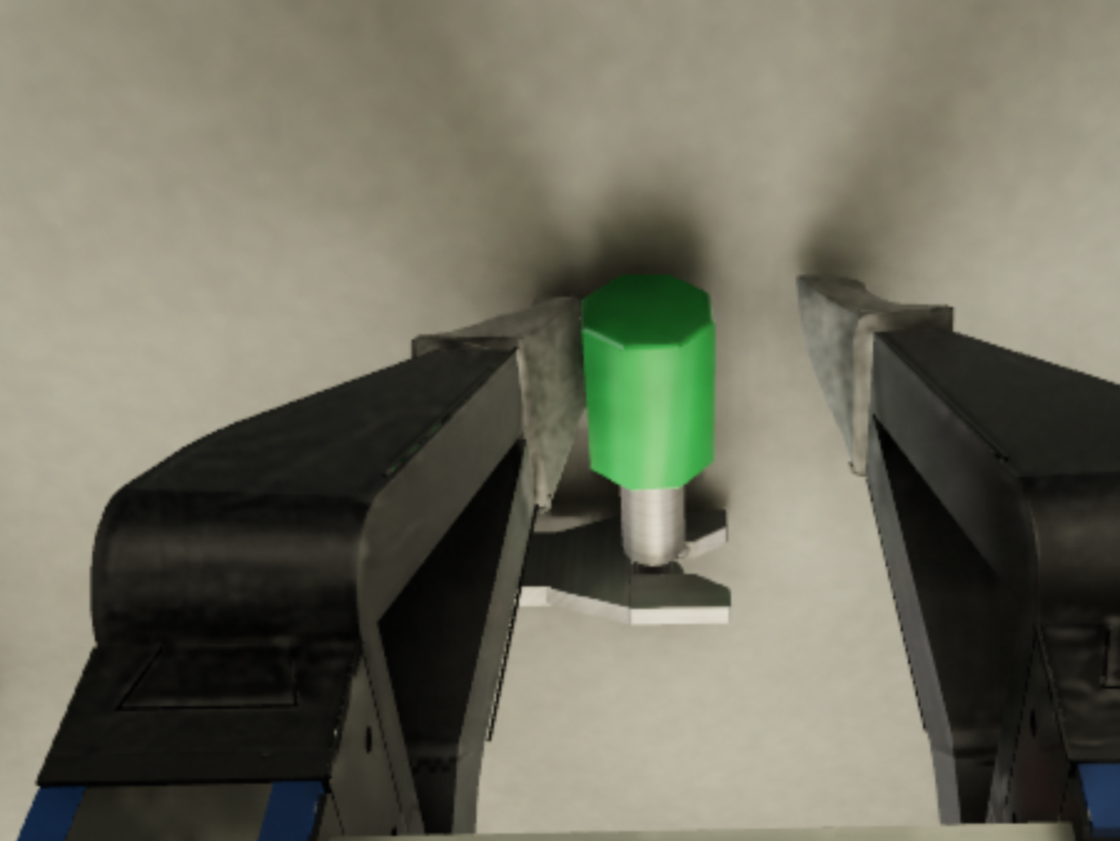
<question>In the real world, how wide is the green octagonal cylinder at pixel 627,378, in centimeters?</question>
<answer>The green octagonal cylinder at pixel 627,378: about 1.5 cm.</answer>
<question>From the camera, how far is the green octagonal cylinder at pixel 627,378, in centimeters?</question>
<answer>I'd estimate 15.9 cm.</answer>
